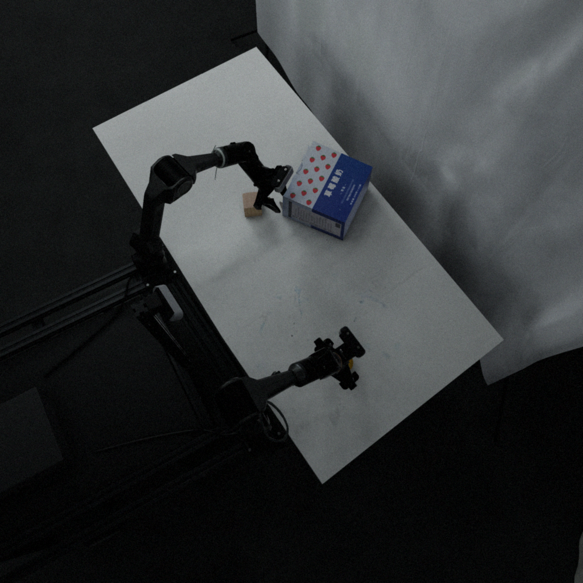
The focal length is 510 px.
Q1. Work out how far the spot at pixel (x=224, y=300) is from the cardboard box at pixel (x=335, y=200). Use a full sentence.
A1. distance from the spot at pixel (x=224, y=300) to the cardboard box at pixel (x=335, y=200) is roughly 0.47 m

Q2. Seen from the camera, which is farther off, the spot at pixel (x=448, y=247) or the cardboard box at pixel (x=335, y=200)? Use a full sentence.
A2. For the spot at pixel (x=448, y=247) versus the cardboard box at pixel (x=335, y=200), the deeper object is the spot at pixel (x=448, y=247).

Q3. Straight-line distance, the spot at pixel (x=350, y=537) to the spot at pixel (x=153, y=171)? Use a full sentence.
A3. The spot at pixel (x=153, y=171) lies at a distance from the spot at pixel (x=350, y=537) of about 1.63 m.

